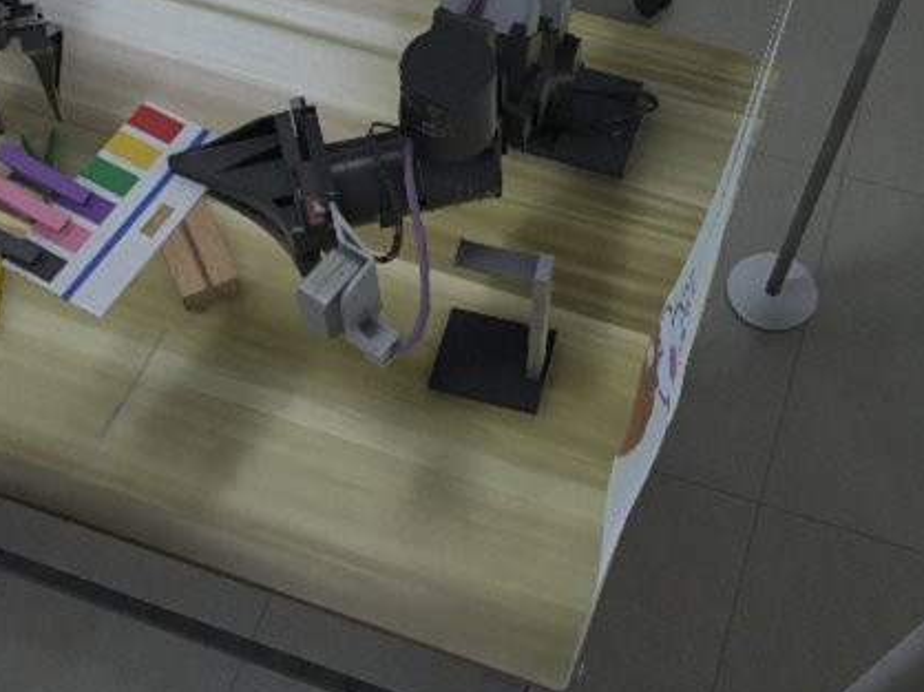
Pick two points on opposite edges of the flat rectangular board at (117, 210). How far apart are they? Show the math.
Actual span ~ 15.2 cm
Edges: (51, 292), (191, 121)
Apparent span = sqrt((191 - 51)**2 + (292 - 121)**2) = 221 px
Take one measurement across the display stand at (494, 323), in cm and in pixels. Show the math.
Actual span ~ 9.0 cm
Edges: (449, 314), (556, 337)
Apparent span = sqrt((556 - 449)**2 + (337 - 314)**2) = 109 px
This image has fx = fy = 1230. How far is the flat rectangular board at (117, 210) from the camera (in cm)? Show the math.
Distance from the camera = focal length * actual span / apparent span = 1230 * 15.2 / 221 = 84.6 cm
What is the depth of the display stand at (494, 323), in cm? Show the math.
Distance from the camera = focal length * actual span / apparent span = 1230 * 9.0 / 109 = 101.6 cm
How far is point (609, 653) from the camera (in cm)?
164.2
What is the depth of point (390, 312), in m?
1.023
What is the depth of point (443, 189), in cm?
79.8
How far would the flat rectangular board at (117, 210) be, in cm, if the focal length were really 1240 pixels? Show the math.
Distance from the camera = focal length * actual span / apparent span = 1240 * 15.2 / 221 = 85.3 cm
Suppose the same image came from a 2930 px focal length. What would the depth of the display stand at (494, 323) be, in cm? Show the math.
Distance from the camera = focal length * actual span / apparent span = 2930 * 9.0 / 109 = 241.9 cm
